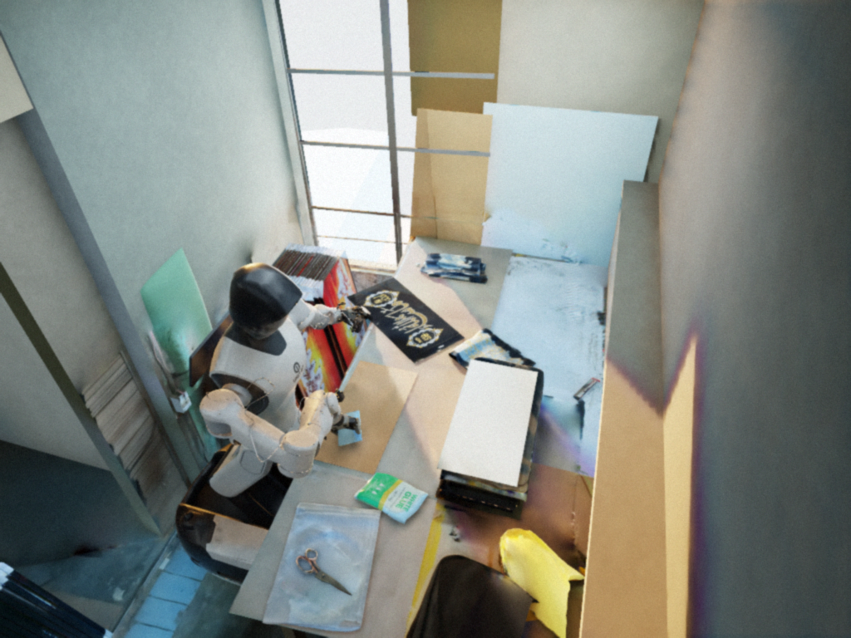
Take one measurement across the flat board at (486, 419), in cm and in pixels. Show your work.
True size ~ 27.1 cm
Endpoints: (454, 412), (527, 429)
Apparent size = sqrt((527 - 454)**2 + (429 - 412)**2) = 75 px
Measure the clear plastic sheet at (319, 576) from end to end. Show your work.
True size ~ 39.4 cm
Endpoints: (311, 627), (332, 505)
Apparent size = sqrt((332 - 311)**2 + (627 - 505)**2) = 124 px
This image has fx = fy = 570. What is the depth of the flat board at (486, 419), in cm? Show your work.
Depth = focal length * true size / apparent size = 570 * 27.1 / 75 = 206.0 cm
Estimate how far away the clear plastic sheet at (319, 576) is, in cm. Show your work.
Depth = focal length * true size / apparent size = 570 * 39.4 / 124 = 181.1 cm
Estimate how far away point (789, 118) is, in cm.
99.4
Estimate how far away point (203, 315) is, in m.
2.548
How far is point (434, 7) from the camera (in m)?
2.582
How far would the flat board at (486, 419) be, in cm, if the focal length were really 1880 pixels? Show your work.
Depth = focal length * true size / apparent size = 1880 * 27.1 / 75 = 679.3 cm
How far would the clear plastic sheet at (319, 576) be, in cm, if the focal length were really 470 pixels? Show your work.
Depth = focal length * true size / apparent size = 470 * 39.4 / 124 = 149.3 cm
